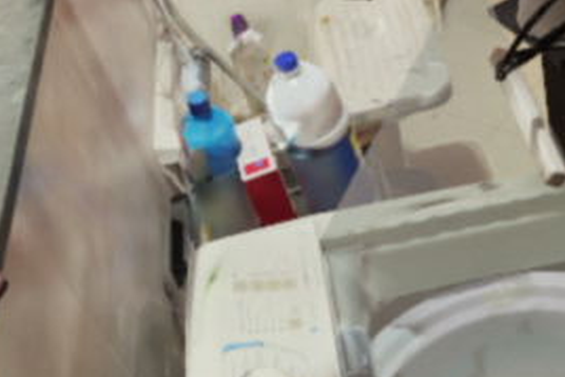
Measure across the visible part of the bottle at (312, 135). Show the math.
Actual span ≈ 10.2 cm
Opposite edges: (282, 151), (349, 118)
Apparent span = √((349 − 282)² + (151 − 118)²) = 75 px
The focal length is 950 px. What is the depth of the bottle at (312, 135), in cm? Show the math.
Distance from the camera = focal length × actual span / apparent span = 950 × 10.2 / 75 = 129.2 cm
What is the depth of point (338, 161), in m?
1.315
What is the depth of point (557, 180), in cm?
71.6
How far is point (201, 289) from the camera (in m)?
1.083
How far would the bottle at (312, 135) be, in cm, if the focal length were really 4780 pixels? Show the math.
Distance from the camera = focal length × actual span / apparent span = 4780 × 10.2 / 75 = 650.1 cm
